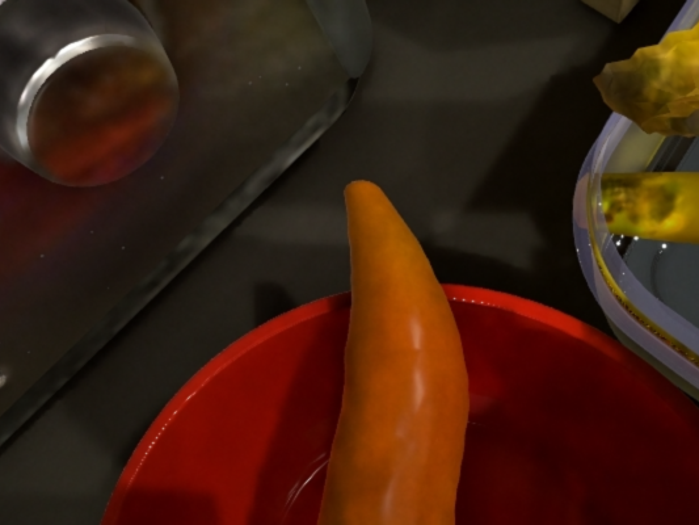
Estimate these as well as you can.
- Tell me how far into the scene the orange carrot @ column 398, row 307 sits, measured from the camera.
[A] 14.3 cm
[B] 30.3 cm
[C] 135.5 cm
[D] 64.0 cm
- A
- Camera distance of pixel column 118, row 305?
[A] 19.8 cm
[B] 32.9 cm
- A
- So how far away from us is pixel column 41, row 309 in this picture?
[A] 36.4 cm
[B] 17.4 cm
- B
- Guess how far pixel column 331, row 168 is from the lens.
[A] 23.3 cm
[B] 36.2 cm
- A
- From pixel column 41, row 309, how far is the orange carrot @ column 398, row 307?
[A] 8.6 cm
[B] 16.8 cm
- A
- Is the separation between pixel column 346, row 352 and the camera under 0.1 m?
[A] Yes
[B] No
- B
